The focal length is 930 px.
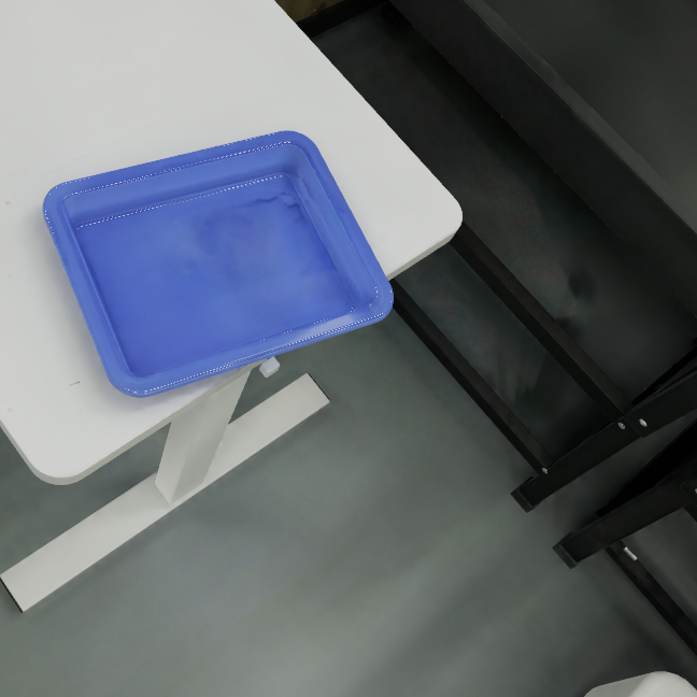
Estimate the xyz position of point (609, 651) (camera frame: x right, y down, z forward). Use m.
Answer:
(0.480, 0.560, 1.772)

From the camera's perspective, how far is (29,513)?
158.6 centimetres

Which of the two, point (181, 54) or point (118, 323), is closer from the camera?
point (118, 323)

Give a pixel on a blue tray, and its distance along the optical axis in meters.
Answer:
(241,264), 1.035 meters

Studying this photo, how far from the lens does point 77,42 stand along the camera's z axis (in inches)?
43.76

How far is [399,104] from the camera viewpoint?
2.225 metres

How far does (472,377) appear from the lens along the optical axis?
1.787 metres

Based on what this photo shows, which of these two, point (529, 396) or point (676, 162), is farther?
point (529, 396)

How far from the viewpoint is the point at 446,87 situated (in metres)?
2.289

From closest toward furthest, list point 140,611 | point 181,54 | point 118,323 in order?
point 118,323, point 181,54, point 140,611

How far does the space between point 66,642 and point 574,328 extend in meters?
1.228

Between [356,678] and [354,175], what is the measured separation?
91.8 cm

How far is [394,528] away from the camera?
69.28 inches

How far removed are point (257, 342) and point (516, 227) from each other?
132.2cm

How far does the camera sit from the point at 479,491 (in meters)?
1.842

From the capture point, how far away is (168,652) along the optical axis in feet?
5.093

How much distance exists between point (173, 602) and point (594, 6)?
119.5cm

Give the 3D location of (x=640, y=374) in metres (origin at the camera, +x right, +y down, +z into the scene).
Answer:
(0.625, 0.057, 2.068)
